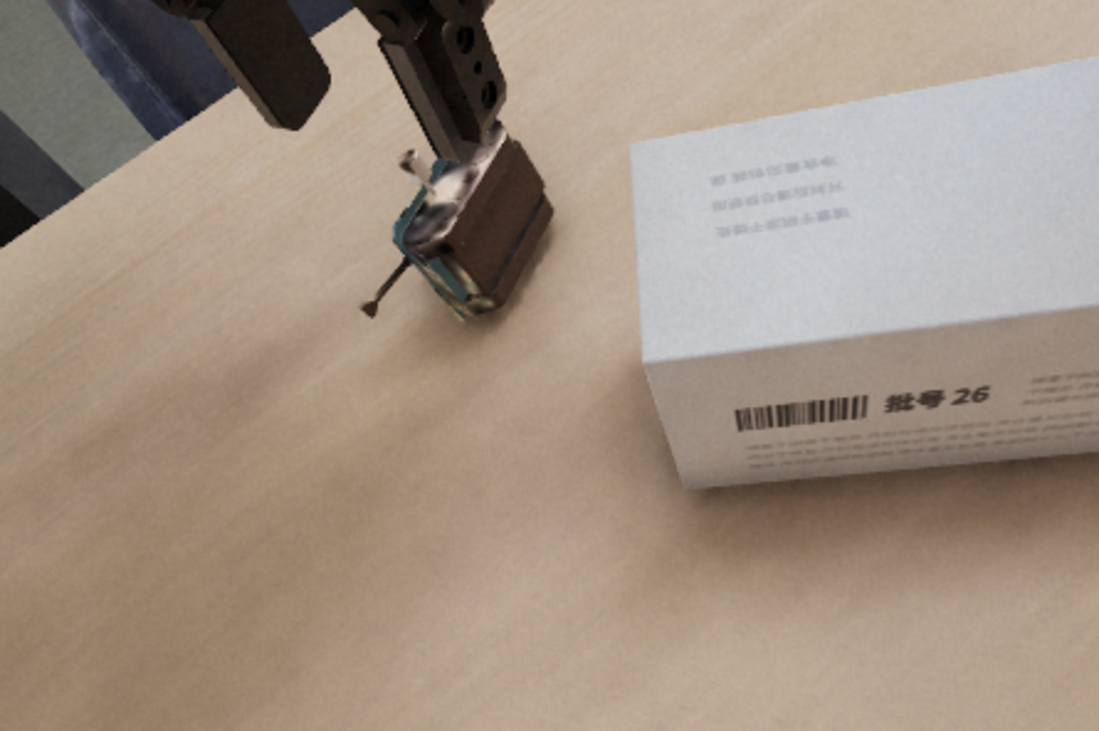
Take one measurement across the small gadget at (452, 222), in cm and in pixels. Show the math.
True size ≈ 4.2 cm
Opposite edges: (402, 209), (535, 245)
Apparent size = sqrt((535 - 402)^2 + (245 - 209)^2) = 138 px
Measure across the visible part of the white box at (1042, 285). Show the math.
True size ≈ 8.3 cm
Opposite edges: (1003, 74), (1074, 454)
Apparent size = sqrt((1074 - 1003)^2 + (454 - 74)^2) = 387 px
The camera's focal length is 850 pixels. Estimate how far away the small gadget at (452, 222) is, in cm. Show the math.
Distance = focal length * true size / apparent size = 850 * 4.2 / 138 = 25.9 cm
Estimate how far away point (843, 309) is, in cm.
15.7
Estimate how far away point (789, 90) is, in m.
0.27
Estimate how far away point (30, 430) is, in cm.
28.1
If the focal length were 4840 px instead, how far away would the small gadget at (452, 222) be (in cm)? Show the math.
Distance = focal length * true size / apparent size = 4840 * 4.2 / 138 = 147.3 cm
